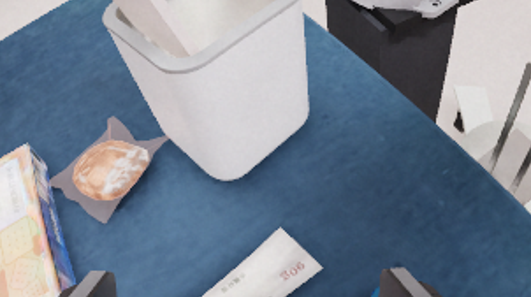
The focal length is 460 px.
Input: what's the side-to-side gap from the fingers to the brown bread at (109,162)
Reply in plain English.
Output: 14.0 cm left, roughly.
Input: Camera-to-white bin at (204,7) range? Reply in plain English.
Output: Roughly 46.8 cm.
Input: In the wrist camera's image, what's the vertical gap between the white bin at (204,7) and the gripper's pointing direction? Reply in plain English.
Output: Moving 16.0 cm up aligns it.
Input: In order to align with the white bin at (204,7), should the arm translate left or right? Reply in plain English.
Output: That's left.
